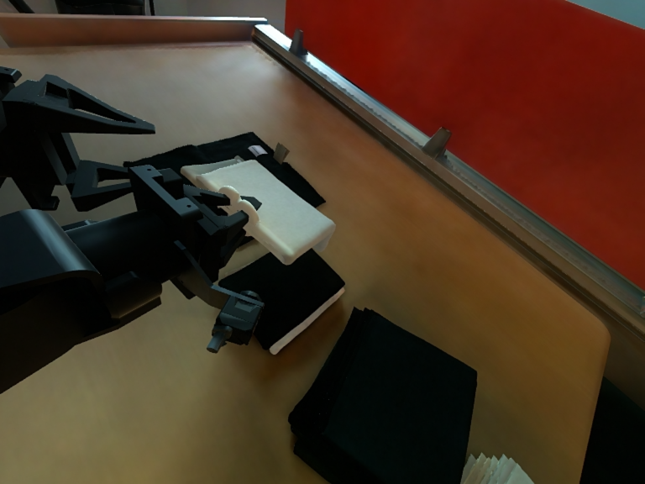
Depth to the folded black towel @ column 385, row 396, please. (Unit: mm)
265 mm

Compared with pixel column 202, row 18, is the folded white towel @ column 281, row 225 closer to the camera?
yes

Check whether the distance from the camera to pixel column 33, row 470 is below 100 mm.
no

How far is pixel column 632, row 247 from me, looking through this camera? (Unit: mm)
465 mm

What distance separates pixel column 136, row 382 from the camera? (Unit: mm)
296 mm

